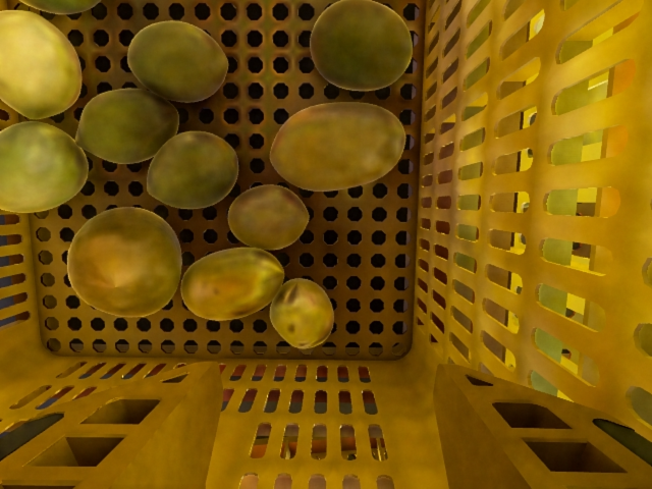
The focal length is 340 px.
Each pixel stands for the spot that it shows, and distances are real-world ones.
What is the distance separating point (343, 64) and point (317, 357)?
22.2 cm

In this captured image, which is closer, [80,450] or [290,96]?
[80,450]

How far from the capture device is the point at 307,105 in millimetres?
261

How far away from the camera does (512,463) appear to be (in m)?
0.05

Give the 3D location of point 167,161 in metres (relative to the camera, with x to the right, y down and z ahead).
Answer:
(-0.101, -0.053, 0.217)

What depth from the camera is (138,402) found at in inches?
2.78

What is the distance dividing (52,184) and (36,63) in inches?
2.98

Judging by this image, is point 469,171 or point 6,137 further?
point 6,137

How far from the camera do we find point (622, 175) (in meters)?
0.08

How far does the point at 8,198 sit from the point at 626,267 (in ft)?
1.05

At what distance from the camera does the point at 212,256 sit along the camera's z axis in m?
0.24

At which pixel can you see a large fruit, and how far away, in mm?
(136,281), 207 mm

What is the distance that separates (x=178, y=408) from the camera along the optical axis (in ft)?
0.22

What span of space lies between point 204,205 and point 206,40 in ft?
0.35

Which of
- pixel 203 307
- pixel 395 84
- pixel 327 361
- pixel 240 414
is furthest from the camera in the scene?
pixel 327 361

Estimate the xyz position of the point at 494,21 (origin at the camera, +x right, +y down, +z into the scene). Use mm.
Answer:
(74, -97, 148)

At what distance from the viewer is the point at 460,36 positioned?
185 mm

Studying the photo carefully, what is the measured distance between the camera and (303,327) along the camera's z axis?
9.13 inches
